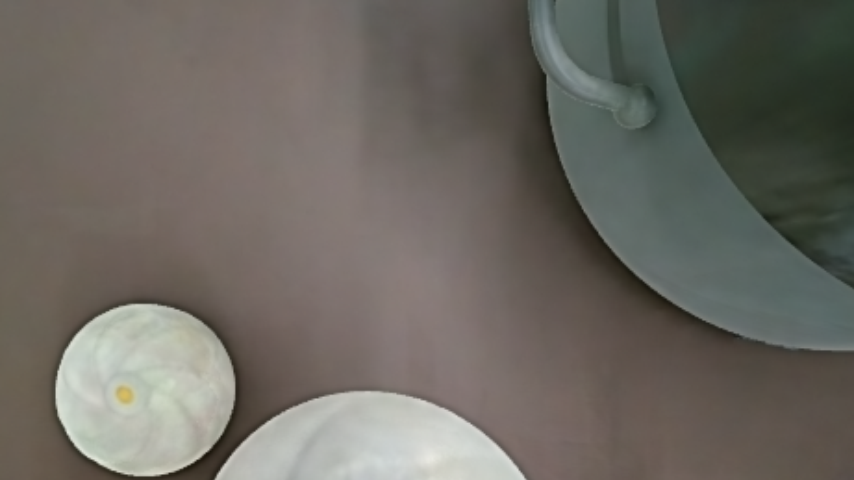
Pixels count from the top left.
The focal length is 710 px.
Tell me how far into the scene the white bun at [123, 403] sits, measured from the camera. In camera coordinates, the white bun at [123, 403] has a depth of 12.0 inches.
Does the width of the white bun at [123, 403] exceed 1.7 inches? Answer yes or no. yes
i need the depth for the grey pot at [608, 15] In this image, the depth of the grey pot at [608, 15] is roughly 9.8 inches.
